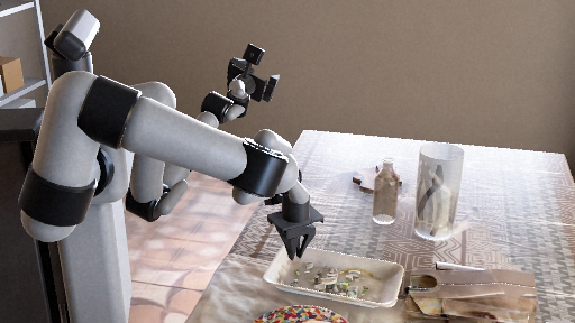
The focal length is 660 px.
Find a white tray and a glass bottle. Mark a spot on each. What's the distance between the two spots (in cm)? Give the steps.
White tray: pixel (380, 295), depth: about 133.2 cm
Glass bottle: pixel (381, 213), depth: about 159.2 cm
Offset across the image: about 15.0 cm
Depth offset = 159.2 - 133.2 = 26.0 cm
Distance = sqrt(offset across the image^2 + depth offset^2) = sqrt(15.0^2 + 26.0^2) = 30.0 cm
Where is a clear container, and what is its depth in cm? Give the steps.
Pixel: (439, 164)
Edge pixels: (434, 239), (442, 142)
Apparent span = sqrt((442 - 434)^2 + (239 - 142)^2) = 97 px
Real span: about 22.7 cm
Depth = focal length * real span / apparent span = 660 * 22.7 / 97 = 154.5 cm
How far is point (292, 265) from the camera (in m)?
1.43
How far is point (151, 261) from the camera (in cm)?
290.7
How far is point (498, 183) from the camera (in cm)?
182.0
